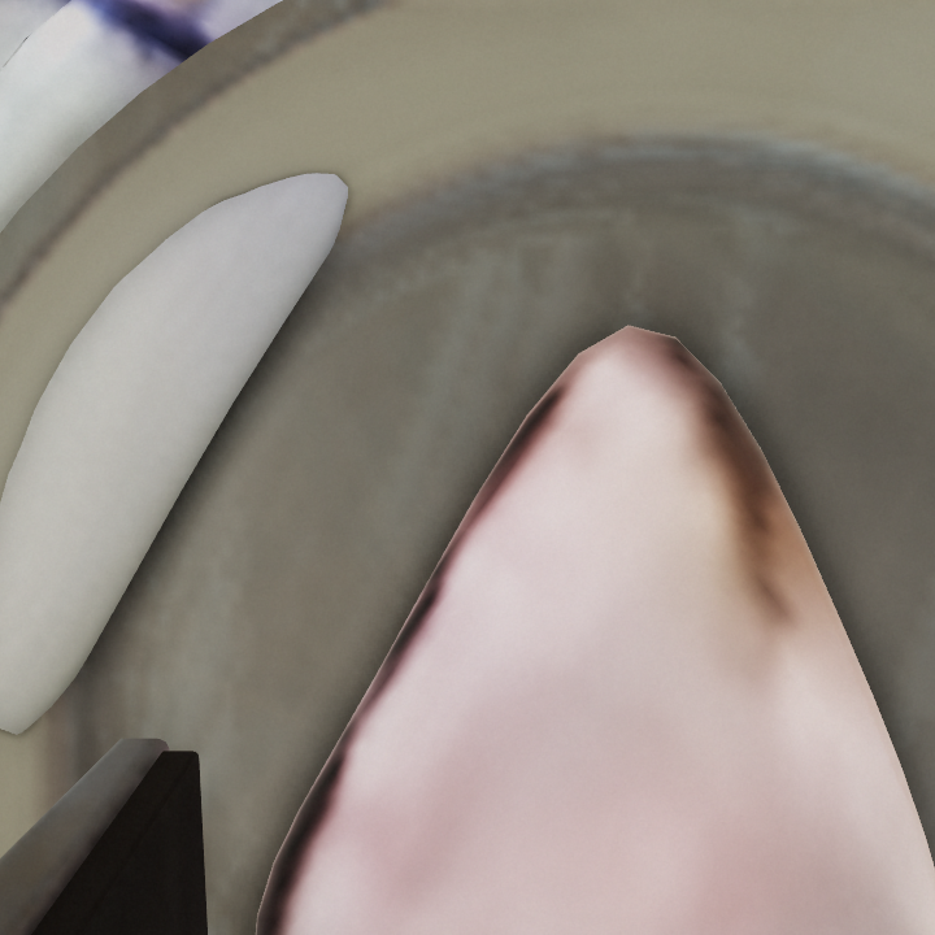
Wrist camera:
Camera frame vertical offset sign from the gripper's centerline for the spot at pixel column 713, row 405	up
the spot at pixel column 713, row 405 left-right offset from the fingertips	0.8 in right
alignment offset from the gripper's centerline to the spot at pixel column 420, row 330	1.0 in left, 1.5 in up
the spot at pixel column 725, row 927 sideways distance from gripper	0.7 in right
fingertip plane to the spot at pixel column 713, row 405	2.8 in
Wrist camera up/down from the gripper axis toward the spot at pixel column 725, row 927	down
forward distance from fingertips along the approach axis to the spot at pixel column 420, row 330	3.7 in
